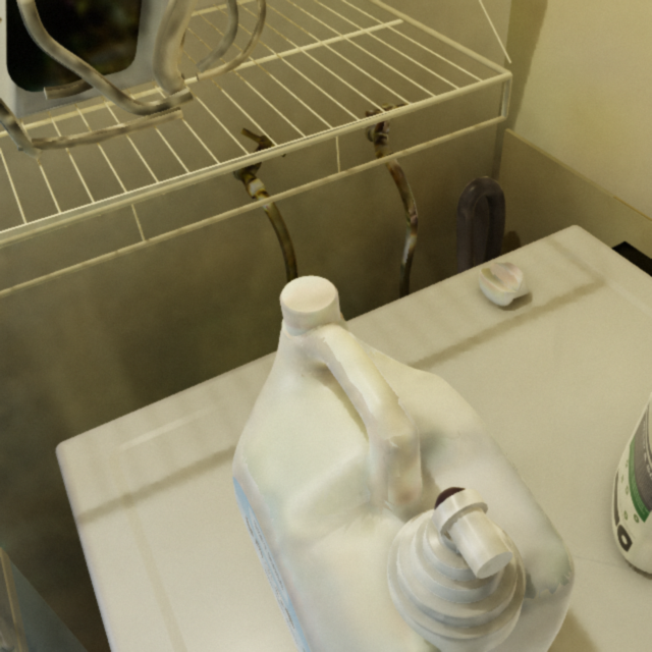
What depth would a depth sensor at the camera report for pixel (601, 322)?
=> 0.752 m
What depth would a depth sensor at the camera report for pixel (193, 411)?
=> 0.701 m
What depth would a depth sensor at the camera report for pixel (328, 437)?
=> 0.405 m
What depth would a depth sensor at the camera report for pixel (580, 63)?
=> 0.936 m
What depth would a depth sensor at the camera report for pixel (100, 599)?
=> 0.564 m
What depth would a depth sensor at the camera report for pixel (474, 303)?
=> 0.789 m
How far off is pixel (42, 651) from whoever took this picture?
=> 0.704 m
